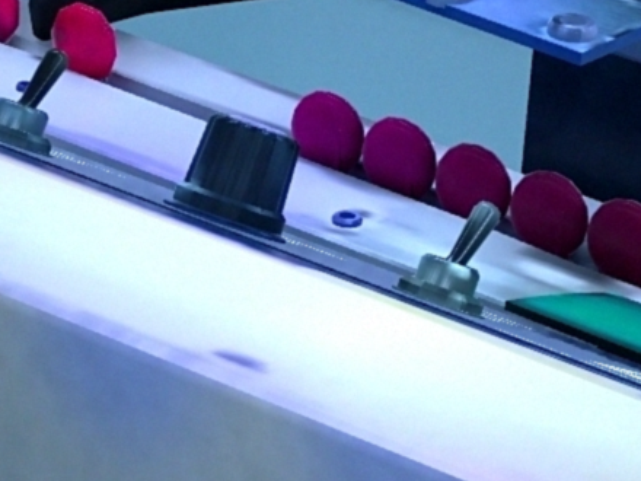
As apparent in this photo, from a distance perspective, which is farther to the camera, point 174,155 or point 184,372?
point 174,155

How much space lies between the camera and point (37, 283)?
668 millimetres

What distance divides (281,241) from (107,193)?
0.04 metres

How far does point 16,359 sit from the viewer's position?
666 mm

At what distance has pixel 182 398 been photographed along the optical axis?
0.64 metres

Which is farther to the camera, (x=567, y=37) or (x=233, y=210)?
(x=567, y=37)

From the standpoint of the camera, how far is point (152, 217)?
69.9 cm

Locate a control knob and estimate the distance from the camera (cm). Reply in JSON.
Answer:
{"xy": [248, 161], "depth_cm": 72.5}

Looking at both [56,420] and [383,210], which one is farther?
[383,210]

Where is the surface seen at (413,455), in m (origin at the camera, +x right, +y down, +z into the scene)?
(0.016, 0.036, 0.617)

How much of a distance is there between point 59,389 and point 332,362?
5.2 centimetres

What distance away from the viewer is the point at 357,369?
0.64m

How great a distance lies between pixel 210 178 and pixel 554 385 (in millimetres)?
110

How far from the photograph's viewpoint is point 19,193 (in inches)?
27.77

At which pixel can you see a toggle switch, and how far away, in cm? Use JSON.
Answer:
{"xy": [459, 252], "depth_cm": 70.4}

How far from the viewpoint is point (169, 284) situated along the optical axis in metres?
0.67

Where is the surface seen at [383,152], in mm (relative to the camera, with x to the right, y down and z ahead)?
(14, -20, 836)

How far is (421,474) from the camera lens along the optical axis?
2.017ft

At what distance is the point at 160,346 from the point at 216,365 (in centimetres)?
1.2
